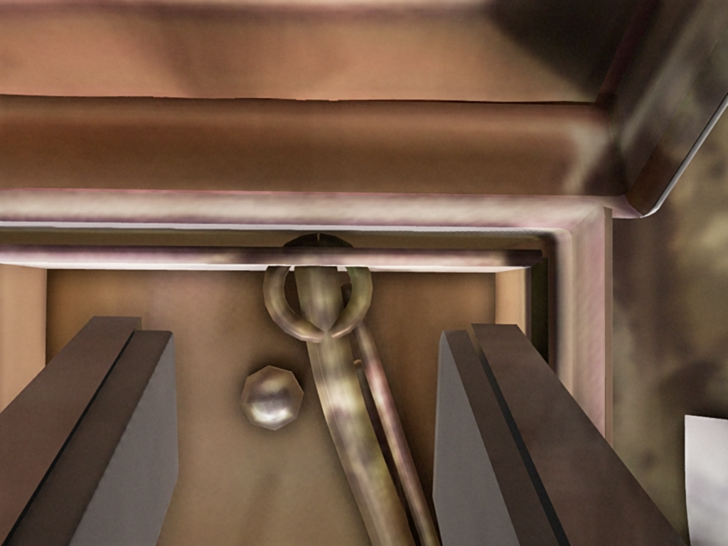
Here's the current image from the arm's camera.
Quick one: depth of the round stud at pixel (266, 392), in inches? 4.1 inches
What distance is the spot at pixel (209, 389) from the camera at, in inches? 4.3 inches
Distance of the hair clip at pixel (357, 412) from the lens, in inches? 3.8 inches
